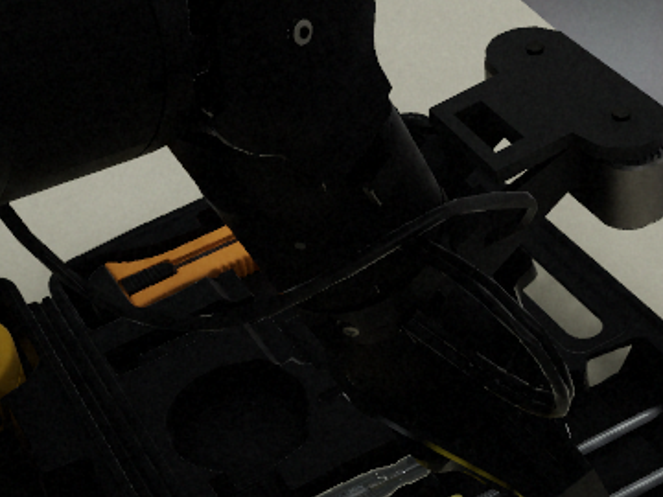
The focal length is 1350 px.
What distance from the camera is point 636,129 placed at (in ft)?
1.30

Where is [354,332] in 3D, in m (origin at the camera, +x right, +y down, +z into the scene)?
(0.007, 0.024, 0.391)

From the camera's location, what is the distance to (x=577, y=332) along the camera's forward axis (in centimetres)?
59.9

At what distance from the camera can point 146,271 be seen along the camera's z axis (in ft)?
2.04

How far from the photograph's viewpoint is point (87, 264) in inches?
24.95

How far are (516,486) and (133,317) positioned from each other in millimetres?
120

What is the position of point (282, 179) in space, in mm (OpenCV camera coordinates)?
(-12, -17, 339)

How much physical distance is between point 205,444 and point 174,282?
0.09 m

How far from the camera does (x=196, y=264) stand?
0.62 m

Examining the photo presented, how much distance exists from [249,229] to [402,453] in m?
0.19

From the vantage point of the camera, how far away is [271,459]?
0.54m

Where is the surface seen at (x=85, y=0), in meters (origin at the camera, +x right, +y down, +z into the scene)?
(-0.051, -0.051, 0.279)

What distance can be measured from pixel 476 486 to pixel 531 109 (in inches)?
6.90

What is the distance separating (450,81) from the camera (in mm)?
766

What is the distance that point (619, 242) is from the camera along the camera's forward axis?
64.5cm

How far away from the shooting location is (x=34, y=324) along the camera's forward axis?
1.926ft
